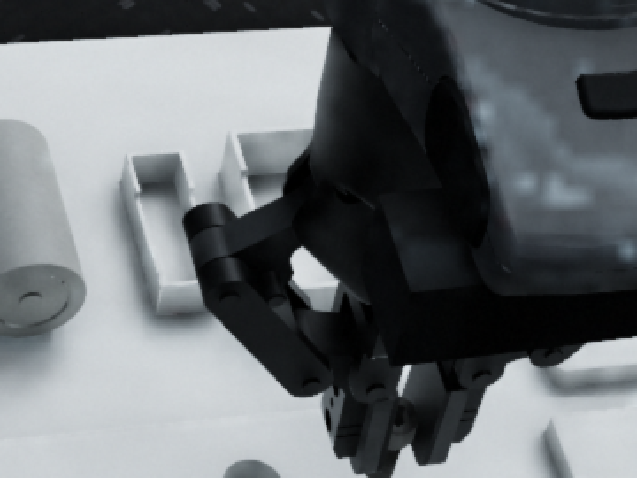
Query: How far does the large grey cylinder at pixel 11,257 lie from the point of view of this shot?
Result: 71.9 centimetres
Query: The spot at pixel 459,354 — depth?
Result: 51.5 centimetres
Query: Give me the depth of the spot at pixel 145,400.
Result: 73.4 centimetres
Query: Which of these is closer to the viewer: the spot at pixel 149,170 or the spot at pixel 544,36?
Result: The spot at pixel 544,36
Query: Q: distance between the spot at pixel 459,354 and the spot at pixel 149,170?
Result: 28.7 centimetres
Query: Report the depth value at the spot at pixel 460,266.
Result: 49.9 centimetres
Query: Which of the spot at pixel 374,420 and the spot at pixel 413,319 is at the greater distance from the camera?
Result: The spot at pixel 374,420
